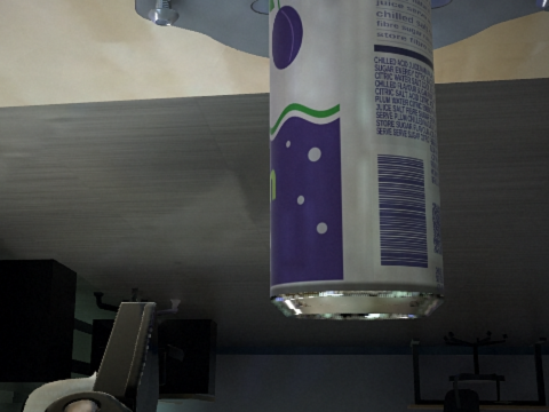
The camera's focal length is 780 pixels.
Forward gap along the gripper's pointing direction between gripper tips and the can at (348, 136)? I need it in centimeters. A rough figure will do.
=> ~6 cm
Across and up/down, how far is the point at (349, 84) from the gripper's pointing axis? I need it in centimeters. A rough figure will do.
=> right by 1 cm; up by 4 cm
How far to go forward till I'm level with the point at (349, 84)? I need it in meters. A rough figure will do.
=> ~0.07 m
